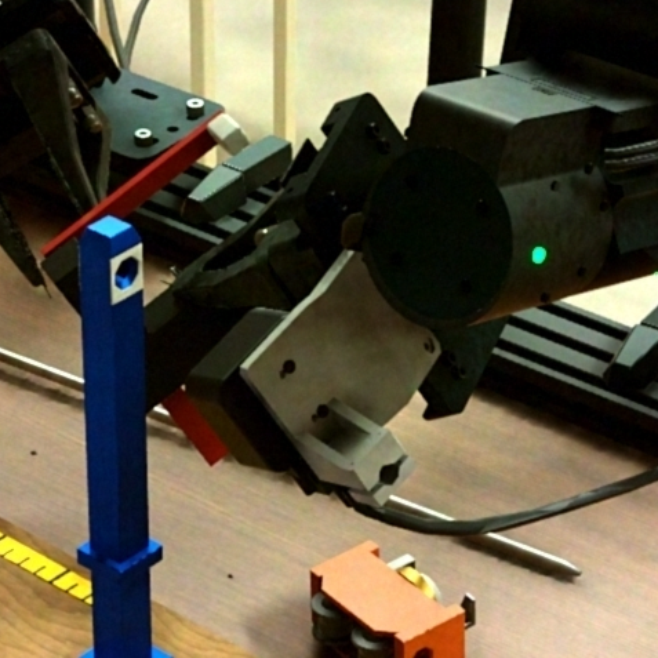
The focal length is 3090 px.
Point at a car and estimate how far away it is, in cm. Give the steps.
Location: (382, 617)
Edges: (310, 599), (475, 599)
Apparent size = 475 - 310 = 165 px
Real size ≈ 6.6 cm
Depth = focal length × real size / apparent size = 3090 × 6.6 / 165 = 123.6 cm
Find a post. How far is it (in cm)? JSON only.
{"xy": [112, 320], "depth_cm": 94.7}
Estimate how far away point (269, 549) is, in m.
1.29
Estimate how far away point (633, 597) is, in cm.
126.6
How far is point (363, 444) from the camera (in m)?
1.01
